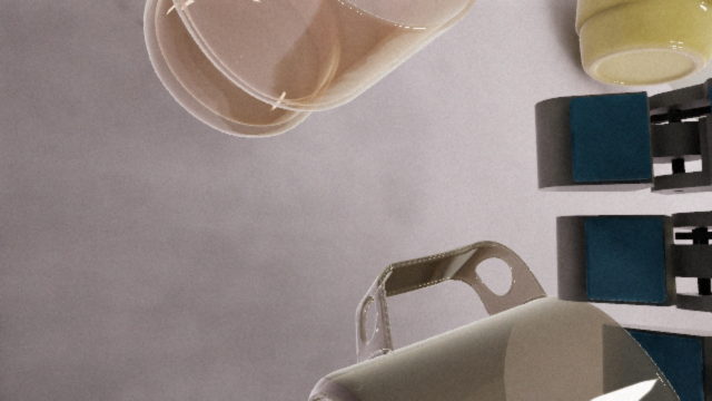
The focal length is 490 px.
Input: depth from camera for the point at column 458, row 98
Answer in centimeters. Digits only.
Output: 26.3
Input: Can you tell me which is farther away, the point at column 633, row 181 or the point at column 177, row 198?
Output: point at column 177, row 198
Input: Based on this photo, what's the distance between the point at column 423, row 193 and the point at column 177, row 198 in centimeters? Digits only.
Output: 11.3
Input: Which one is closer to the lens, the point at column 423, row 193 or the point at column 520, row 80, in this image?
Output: point at column 423, row 193
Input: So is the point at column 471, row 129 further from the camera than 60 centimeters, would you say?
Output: No.
